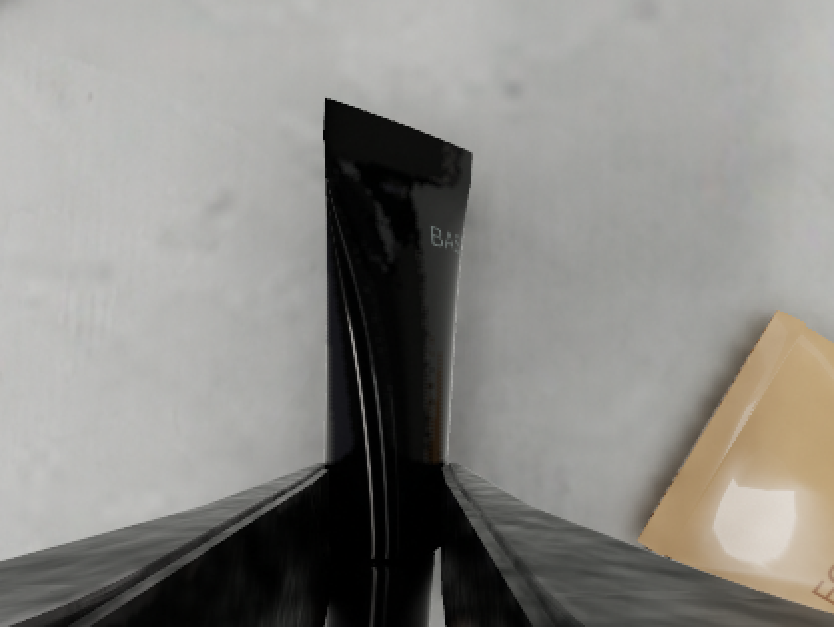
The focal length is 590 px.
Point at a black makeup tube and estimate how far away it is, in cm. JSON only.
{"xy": [376, 222], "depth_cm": 8.2}
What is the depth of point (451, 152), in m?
0.093
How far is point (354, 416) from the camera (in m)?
0.080
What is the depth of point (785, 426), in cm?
11.1
